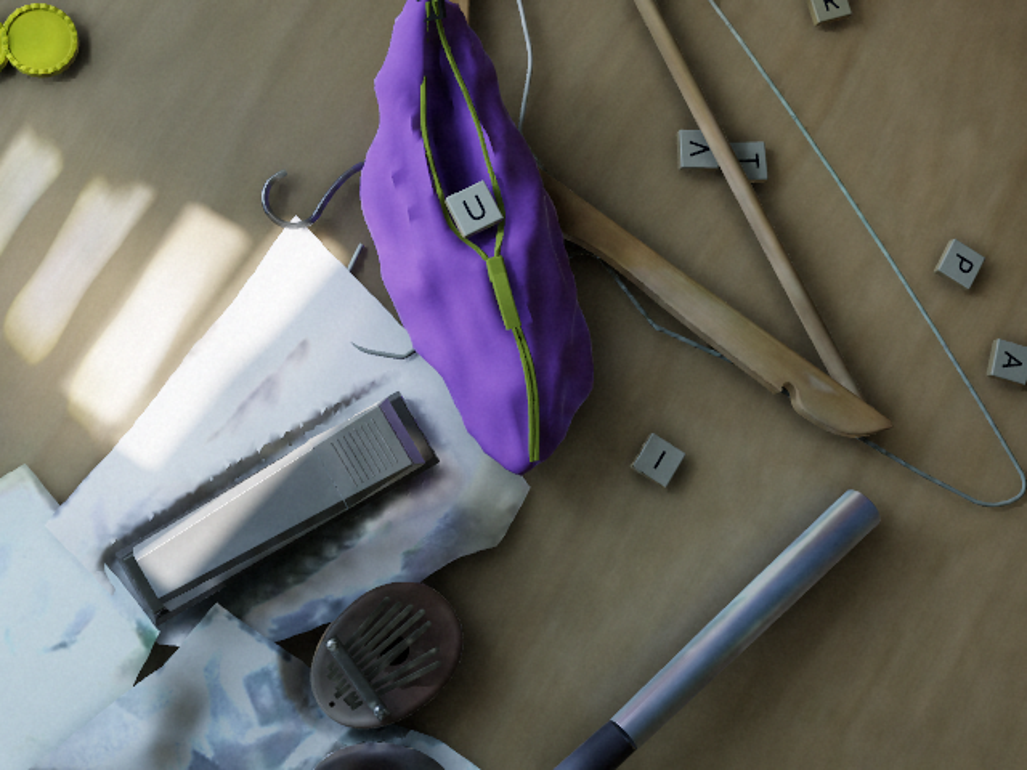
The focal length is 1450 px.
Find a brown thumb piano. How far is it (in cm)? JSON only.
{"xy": [369, 677], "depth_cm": 62.8}
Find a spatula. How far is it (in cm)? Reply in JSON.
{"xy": [620, 741], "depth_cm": 63.1}
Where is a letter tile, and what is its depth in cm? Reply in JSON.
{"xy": [953, 257], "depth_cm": 71.5}
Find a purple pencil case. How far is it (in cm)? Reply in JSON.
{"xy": [451, 106], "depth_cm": 64.3}
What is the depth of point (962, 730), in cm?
69.2
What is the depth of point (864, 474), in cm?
70.0
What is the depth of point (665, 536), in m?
0.68
